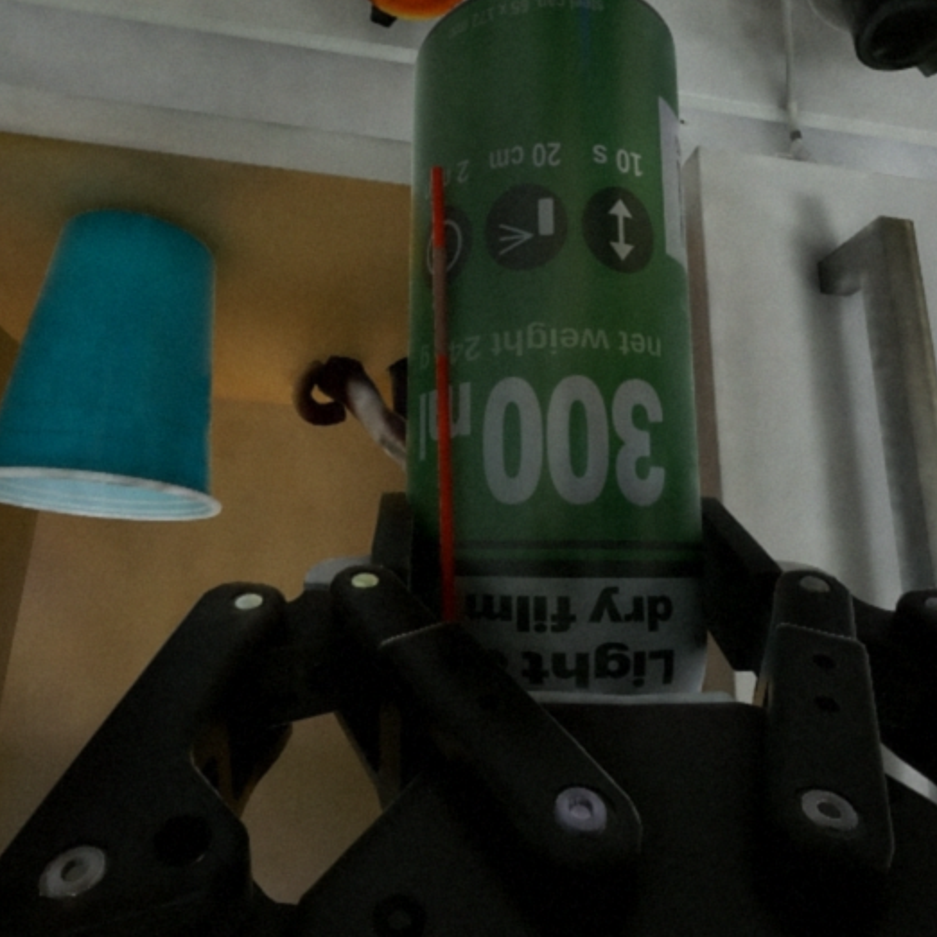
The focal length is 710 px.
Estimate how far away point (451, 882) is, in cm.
7.1
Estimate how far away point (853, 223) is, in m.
0.273
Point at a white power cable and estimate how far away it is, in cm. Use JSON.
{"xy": [790, 101], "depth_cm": 67.9}
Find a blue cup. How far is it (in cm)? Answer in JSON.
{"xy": [142, 374], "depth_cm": 26.9}
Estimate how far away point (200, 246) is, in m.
0.306
